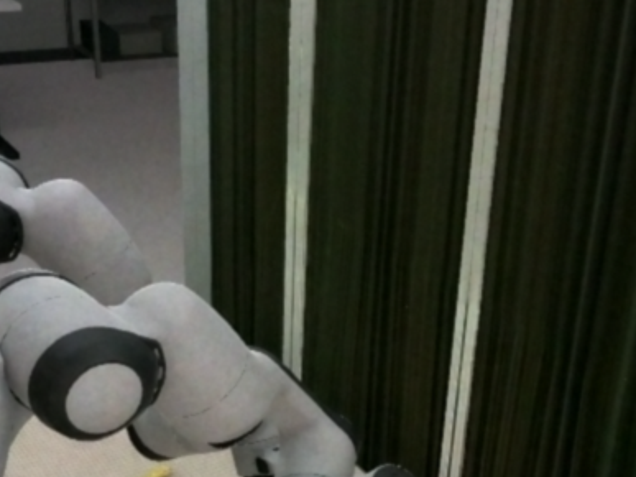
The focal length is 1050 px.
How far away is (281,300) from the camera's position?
7.093 feet

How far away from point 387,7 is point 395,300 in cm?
49.0

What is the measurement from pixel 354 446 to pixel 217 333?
0.324 metres

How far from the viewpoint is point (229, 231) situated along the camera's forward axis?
2.613 m

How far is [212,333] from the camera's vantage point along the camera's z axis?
1.042m

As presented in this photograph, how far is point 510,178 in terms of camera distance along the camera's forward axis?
1531 millimetres

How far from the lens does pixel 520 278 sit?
1.548m

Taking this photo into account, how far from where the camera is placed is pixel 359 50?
5.892ft

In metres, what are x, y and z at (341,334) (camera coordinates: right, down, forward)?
(0.044, 0.184, 2.014)

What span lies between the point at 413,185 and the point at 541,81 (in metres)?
0.354

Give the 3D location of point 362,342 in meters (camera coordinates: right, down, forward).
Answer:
(0.083, 0.194, 1.956)

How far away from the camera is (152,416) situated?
145.4 centimetres

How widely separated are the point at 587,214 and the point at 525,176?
0.132 meters

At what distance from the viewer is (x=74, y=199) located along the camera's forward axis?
4.331ft

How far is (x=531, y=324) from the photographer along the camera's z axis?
154.2 cm

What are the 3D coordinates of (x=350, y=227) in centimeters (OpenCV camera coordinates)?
(6.1, -1.9, 191.4)
